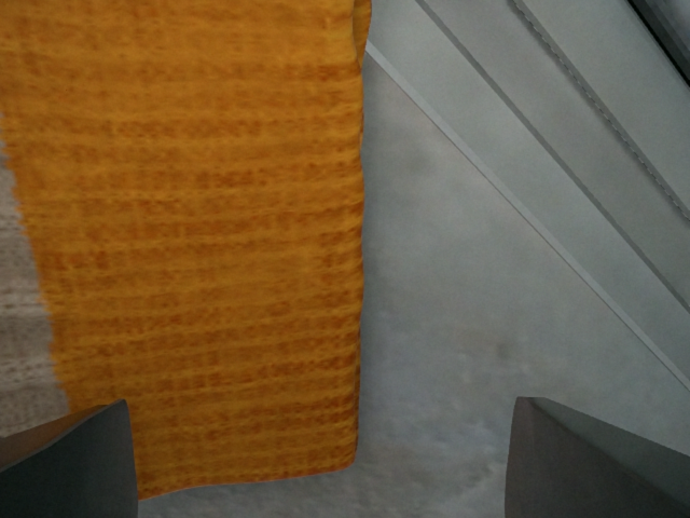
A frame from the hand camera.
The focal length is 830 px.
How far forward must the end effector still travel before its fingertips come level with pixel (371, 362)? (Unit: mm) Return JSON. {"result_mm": 31}
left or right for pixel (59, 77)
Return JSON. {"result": "left"}
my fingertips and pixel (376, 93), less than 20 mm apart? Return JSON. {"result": false}
